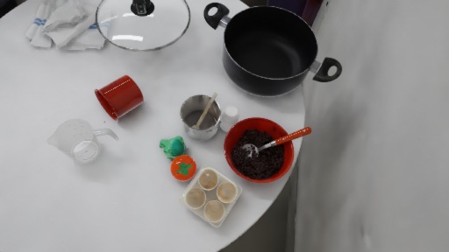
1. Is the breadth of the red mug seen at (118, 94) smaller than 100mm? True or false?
true
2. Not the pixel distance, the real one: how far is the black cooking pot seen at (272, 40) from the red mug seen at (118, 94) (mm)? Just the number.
474
